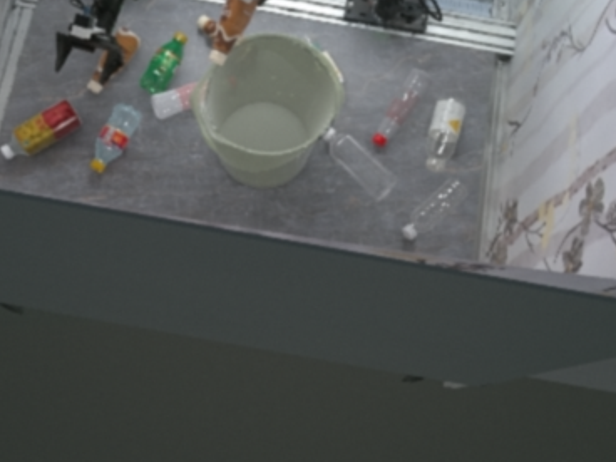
If you stretched a string from the point at (447, 275) straight to the clear plastic bottle at (357, 156), how long would it be, in m? Answer in JSON.
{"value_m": 0.98}
How far would I have to move to get from the point at (208, 265) to the green container at (288, 87) in a straight line, in m? Answer in JSON.
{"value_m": 0.87}
How far off is the green container at (288, 87) from whoever took this picture, in m? Answer in JSON.
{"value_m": 1.81}
Report the depth value at the point at (208, 265). In m, please. Answer in JSON.
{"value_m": 1.02}
